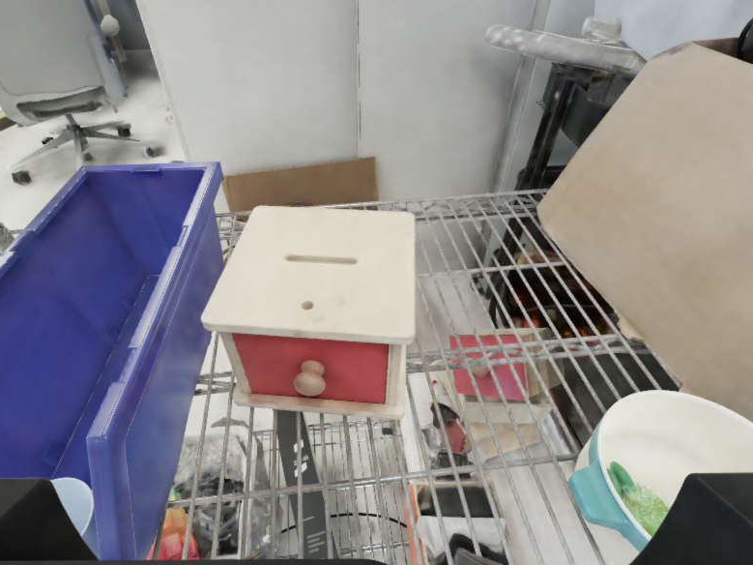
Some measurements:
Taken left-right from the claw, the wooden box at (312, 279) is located 0.034 meters left.
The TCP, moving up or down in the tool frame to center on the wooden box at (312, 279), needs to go 0.041 meters up.
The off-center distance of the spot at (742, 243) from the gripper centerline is 0.328 meters right.
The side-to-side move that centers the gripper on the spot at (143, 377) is 0.123 meters left.
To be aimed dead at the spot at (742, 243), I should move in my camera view up.
